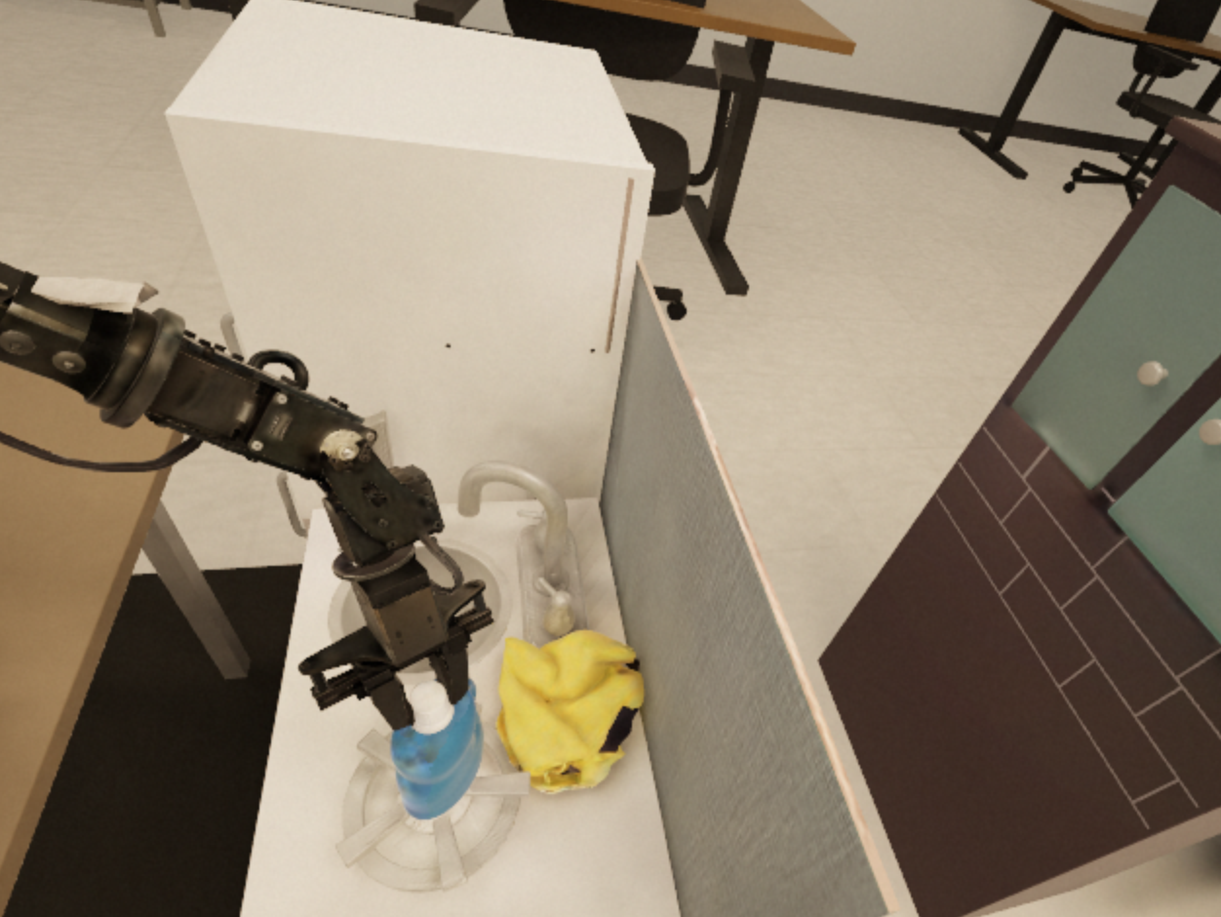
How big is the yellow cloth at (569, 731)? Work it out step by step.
True size: about 12.3 cm
Edge pixels: (569, 634), (569, 788)
Size in pixels = 788 - 634 = 154 px
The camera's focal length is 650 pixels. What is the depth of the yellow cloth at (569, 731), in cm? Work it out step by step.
Distance from the camera = focal length * true size / size in pixels = 650 * 12.3 / 154 = 51.9 cm
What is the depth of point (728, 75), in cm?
132.2
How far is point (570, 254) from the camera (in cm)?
53.1
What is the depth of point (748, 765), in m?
0.351
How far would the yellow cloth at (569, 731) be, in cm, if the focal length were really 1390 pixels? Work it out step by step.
Distance from the camera = focal length * true size / size in pixels = 1390 * 12.3 / 154 = 111.0 cm
